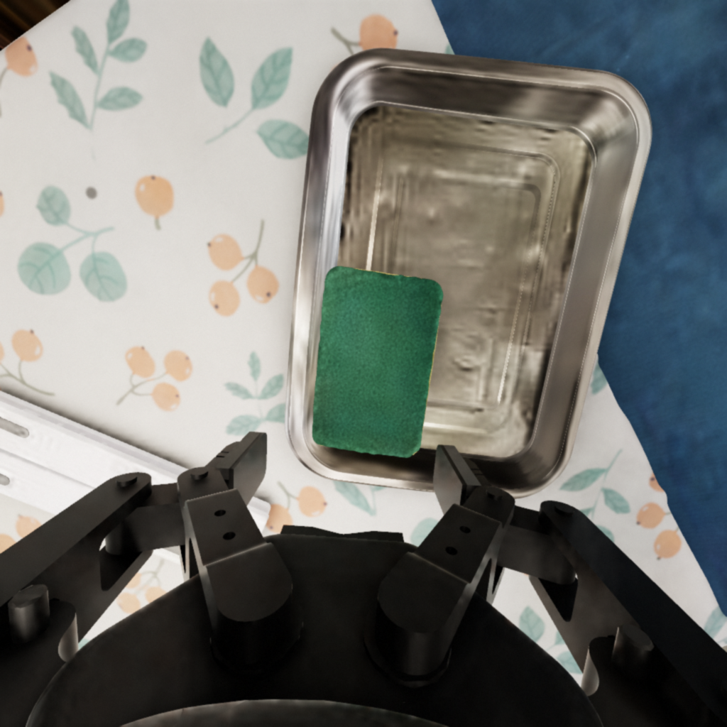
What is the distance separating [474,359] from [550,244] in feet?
0.281

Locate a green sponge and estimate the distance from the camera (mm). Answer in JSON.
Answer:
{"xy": [370, 334], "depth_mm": 185}

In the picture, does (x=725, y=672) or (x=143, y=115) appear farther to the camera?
(x=143, y=115)

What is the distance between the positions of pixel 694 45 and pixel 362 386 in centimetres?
27.9

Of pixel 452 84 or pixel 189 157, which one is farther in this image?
pixel 189 157

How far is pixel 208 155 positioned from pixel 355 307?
136 millimetres

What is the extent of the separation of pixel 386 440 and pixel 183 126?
22.9 centimetres

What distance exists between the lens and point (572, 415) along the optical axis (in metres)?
0.200

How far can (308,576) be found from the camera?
2.64 inches

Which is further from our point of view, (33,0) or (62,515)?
(33,0)

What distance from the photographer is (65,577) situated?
0.223 feet

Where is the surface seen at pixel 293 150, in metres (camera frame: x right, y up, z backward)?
(-0.043, 0.132, -0.200)

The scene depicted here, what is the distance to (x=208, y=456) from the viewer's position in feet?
0.766

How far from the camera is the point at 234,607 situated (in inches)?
1.96

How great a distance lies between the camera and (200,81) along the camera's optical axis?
0.639 feet

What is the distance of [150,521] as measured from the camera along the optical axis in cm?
9.3

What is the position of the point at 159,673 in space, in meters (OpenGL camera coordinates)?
(-0.030, -0.046, -0.048)

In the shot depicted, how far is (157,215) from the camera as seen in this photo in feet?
0.680
